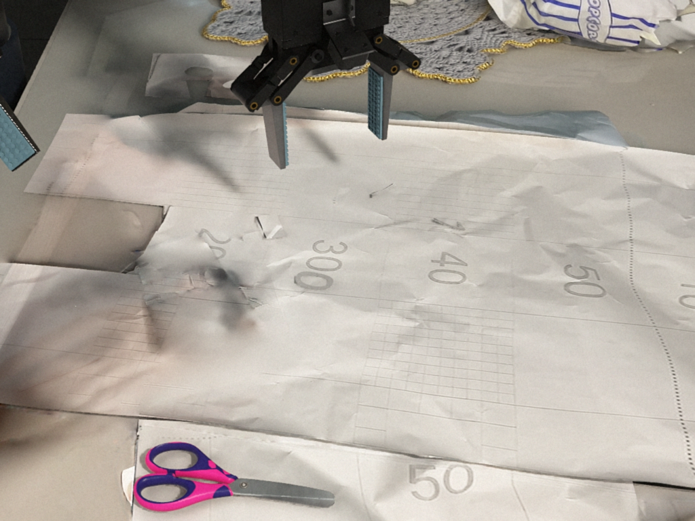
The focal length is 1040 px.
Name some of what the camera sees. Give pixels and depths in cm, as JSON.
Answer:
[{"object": "small paper scrap", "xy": [270, 228], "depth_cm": 90.2}, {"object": "paper offcut", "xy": [225, 70], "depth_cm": 113.8}, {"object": "pink handled scissors", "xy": [210, 474], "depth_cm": 67.7}]

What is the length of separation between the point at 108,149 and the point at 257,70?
9.51 inches

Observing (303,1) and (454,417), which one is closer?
(454,417)

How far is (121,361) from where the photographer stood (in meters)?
0.768

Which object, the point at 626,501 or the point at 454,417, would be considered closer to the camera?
the point at 626,501

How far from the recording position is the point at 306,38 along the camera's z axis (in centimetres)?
79.0

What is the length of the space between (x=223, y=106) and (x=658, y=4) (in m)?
0.495

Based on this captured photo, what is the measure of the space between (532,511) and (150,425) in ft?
0.870

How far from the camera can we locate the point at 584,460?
26.92 inches

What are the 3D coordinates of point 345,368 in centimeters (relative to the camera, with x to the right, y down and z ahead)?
(-0.2, 7.8, 76.0)

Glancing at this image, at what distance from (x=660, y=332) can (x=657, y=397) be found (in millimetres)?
78

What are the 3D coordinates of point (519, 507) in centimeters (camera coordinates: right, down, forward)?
(10.9, 15.7, 66.3)

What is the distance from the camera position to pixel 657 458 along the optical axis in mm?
681

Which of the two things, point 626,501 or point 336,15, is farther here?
point 336,15

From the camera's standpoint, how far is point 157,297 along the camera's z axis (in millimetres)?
829

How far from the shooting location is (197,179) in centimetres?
96.4

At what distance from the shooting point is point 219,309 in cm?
81.9

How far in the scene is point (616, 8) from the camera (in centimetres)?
114.3
